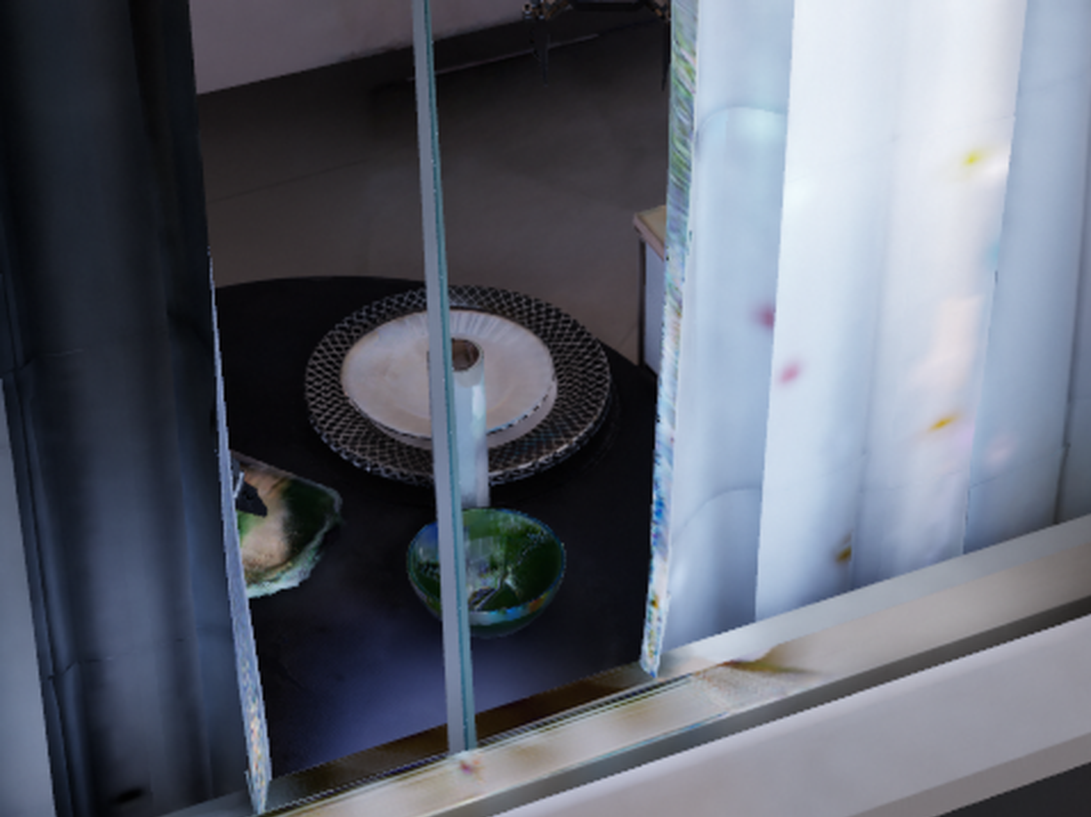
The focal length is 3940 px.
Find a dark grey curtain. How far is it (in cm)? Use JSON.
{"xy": [99, 551], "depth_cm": 292.5}
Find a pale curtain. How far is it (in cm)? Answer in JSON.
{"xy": [834, 99], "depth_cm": 286.8}
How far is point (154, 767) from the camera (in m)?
3.093
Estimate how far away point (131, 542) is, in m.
2.932
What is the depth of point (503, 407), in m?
3.526
